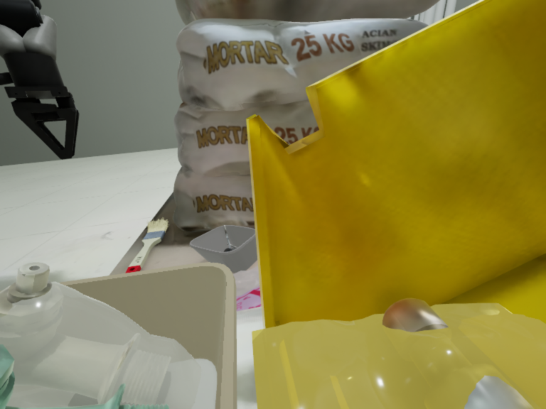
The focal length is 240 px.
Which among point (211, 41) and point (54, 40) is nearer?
point (211, 41)

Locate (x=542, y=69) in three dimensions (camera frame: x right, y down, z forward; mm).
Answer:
(103, -52, 92)

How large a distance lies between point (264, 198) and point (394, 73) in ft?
0.210

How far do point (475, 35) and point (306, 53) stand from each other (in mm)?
316

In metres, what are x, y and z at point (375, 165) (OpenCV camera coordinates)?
(0.040, -0.016, 0.094)

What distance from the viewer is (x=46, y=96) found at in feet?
1.265

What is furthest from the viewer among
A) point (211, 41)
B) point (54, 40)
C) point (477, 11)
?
point (54, 40)

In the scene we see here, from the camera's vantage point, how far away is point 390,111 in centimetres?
8.9

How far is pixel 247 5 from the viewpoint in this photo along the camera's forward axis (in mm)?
355

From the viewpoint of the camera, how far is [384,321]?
0.345 feet

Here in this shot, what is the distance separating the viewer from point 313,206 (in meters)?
0.096

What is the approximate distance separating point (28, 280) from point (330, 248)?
0.399 ft

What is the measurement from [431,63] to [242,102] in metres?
0.338

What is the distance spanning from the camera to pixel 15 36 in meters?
0.333

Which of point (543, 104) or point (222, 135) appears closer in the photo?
point (543, 104)

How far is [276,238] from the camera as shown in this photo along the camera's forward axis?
0.098 m

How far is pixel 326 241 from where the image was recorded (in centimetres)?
10.2
